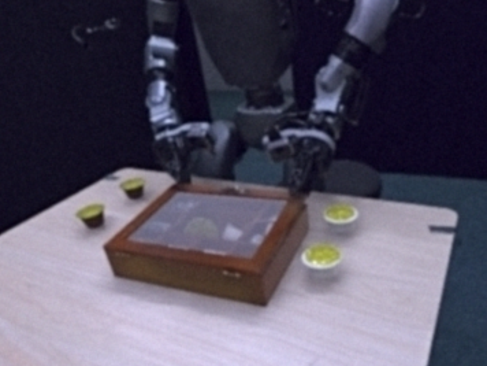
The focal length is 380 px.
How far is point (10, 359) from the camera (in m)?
0.477
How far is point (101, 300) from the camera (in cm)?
55.4
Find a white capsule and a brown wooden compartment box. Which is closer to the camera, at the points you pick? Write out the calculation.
White capsule: at (327, 258), depth ≈ 52.1 cm
Brown wooden compartment box: at (211, 222), depth ≈ 59.2 cm
Compare the depths: 52.1 < 59.2
Closer to the camera: white capsule
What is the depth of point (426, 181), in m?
2.074
